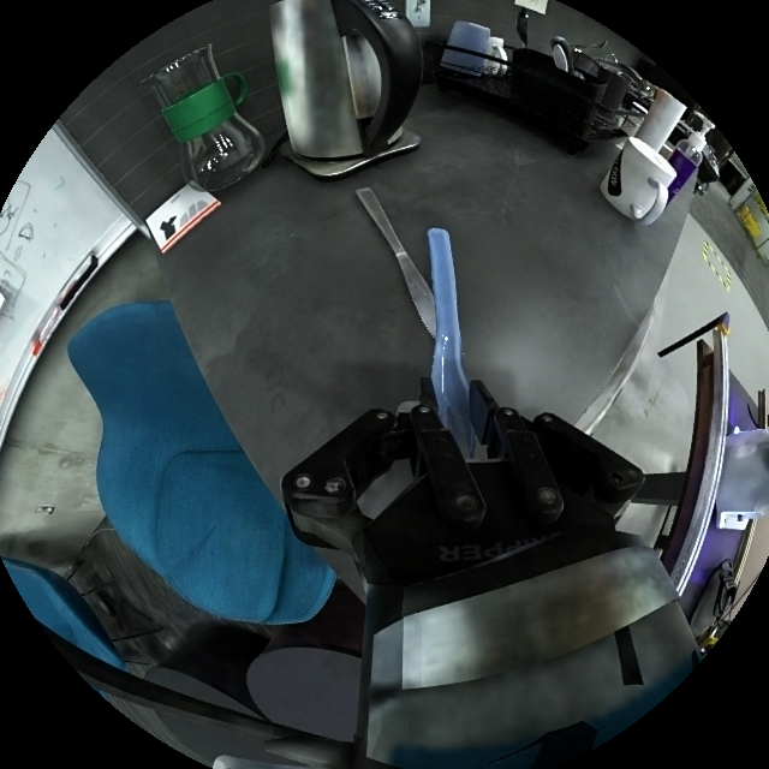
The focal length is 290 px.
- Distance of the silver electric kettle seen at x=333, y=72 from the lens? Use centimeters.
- 16.4 cm
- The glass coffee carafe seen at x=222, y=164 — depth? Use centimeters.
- 25.9 cm
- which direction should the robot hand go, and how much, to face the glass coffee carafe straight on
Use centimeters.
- left 25.7 cm, then up 22.8 cm
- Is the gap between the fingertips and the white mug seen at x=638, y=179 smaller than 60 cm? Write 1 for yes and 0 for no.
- 1
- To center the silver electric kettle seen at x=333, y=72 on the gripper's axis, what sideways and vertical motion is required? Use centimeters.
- left 9.5 cm, then up 28.8 cm
